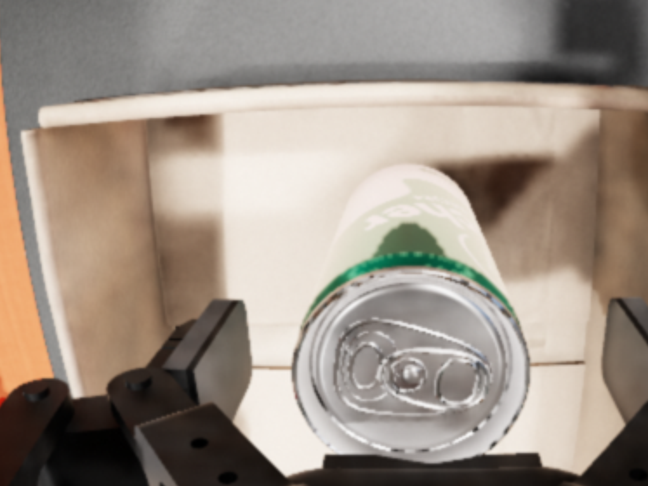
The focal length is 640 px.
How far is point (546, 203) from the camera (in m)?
0.252
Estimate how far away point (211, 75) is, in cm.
24.5
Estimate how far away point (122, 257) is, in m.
0.213
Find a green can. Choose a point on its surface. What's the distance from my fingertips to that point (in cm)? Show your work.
Where the fingertips would meet: pixel (427, 326), depth ≈ 15.3 cm
Green can: pixel (402, 271), depth ≈ 12.7 cm
Ahead = object depth - fingertip depth = 12.7 - 15.3 = -2.6 cm
Right of the fingertips ≈ -0.6 cm
Down from the fingertips ≈ -1.4 cm
Straight-line distance = √(ahead² + right² + down²) = √((-2.6)² + (-0.6)² + (-1.4)²) = 3.0 cm
